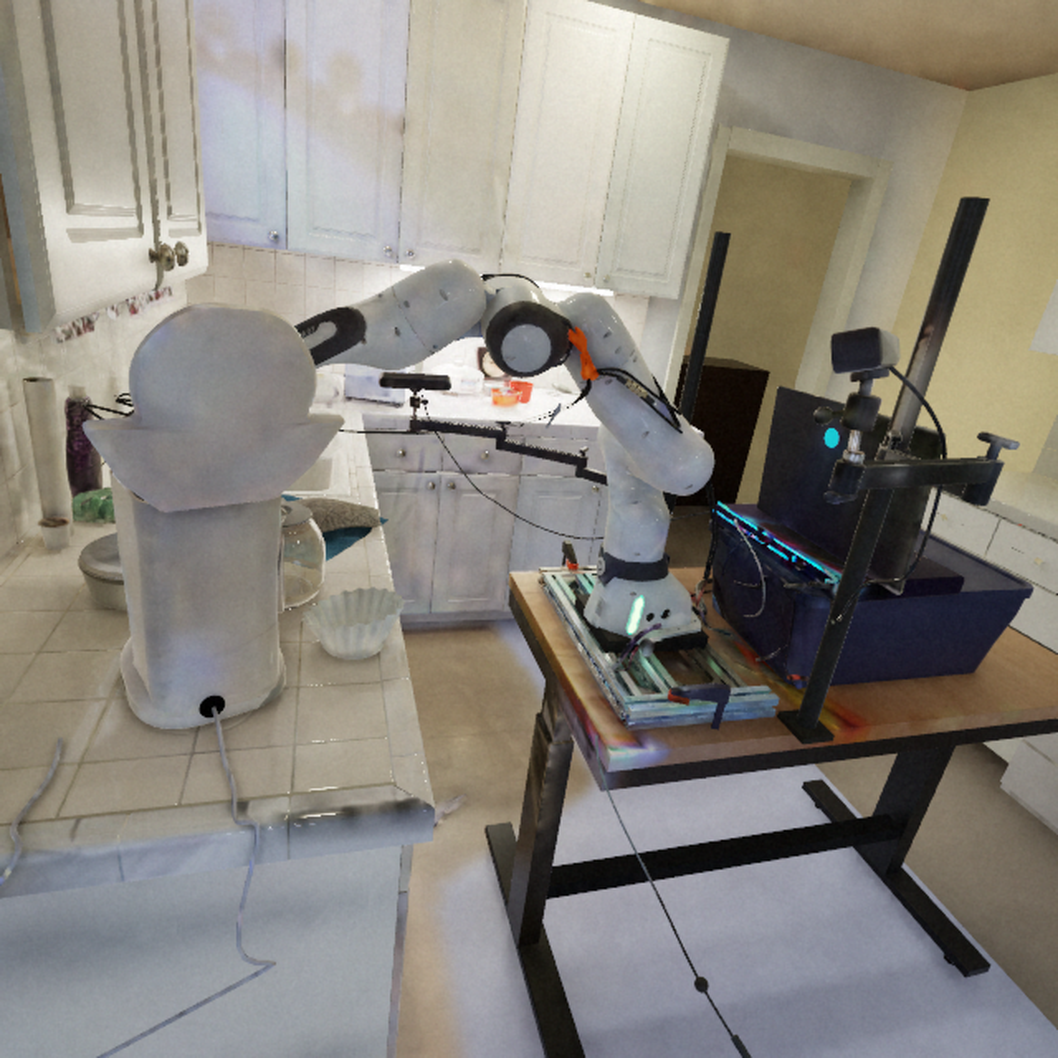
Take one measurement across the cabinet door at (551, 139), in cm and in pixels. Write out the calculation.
Actual span ≈ 38.4 cm
Endpoints: (514, 135), (614, 147)
Span in pixels = √((614 − 514)² + (147 − 135)²) = 101 px
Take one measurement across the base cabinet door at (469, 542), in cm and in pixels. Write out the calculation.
Actual span ≈ 30.1 cm
Endpoints: (436, 540), (510, 546)
Span in pixels = √((510 − 436)² + (546 − 540)²) = 74 px
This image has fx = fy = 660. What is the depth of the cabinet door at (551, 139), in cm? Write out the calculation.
Depth = focal length × actual span / span in pixels = 660 × 38.4 / 101 = 250.9 cm
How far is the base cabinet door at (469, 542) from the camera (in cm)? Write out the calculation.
Depth = focal length × actual span / span in pixels = 660 × 30.1 / 74 = 268.5 cm
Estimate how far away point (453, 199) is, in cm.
239.3
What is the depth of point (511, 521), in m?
2.645
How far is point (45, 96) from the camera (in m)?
0.478
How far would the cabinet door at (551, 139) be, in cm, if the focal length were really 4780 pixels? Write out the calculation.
Depth = focal length × actual span / span in pixels = 4780 × 38.4 / 101 = 1817.3 cm
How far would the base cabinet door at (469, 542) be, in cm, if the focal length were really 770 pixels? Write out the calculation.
Depth = focal length × actual span / span in pixels = 770 × 30.1 / 74 = 313.2 cm
